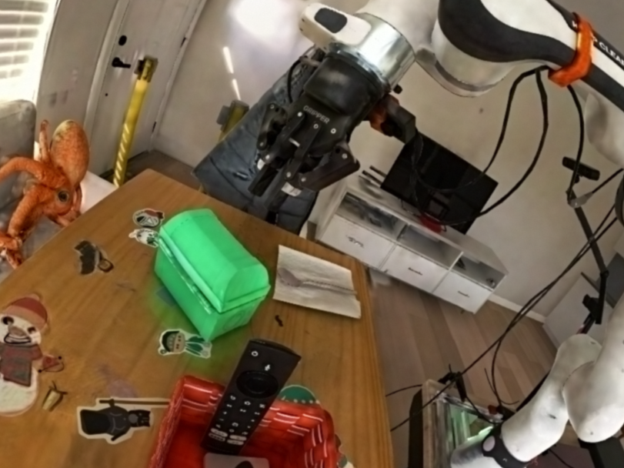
Question: How much more distant than the point at (472, 218) is the point at (265, 305) (metres)?
Answer: 0.141

Question: how far between the silver spoon at (293, 282) and the barrier post at (151, 64)
(Unit: metres)
Answer: 1.415

Question: Could you check which is nearer to the camera, the barrier post at (151, 64) or the black remote control at (229, 426)?
Answer: black remote control

